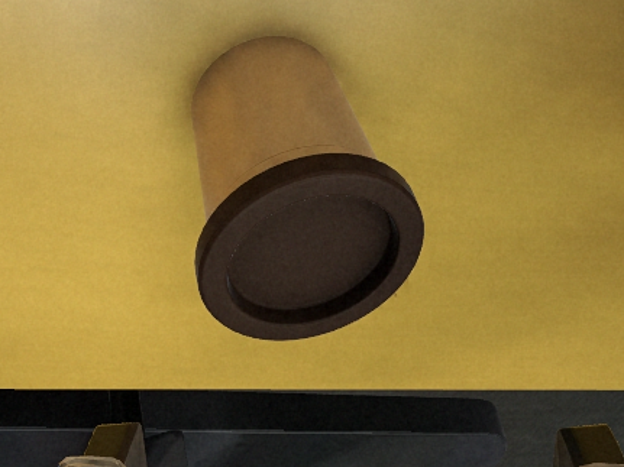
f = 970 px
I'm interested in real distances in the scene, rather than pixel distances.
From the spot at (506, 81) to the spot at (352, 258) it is 3.0 inches.
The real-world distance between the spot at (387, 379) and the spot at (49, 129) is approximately 6.1 inches.
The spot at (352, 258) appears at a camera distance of 8.0 inches.
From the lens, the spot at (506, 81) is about 9.8 inches away.
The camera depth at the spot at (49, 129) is 8.9 inches.
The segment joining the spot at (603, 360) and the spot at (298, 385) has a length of 4.6 inches.
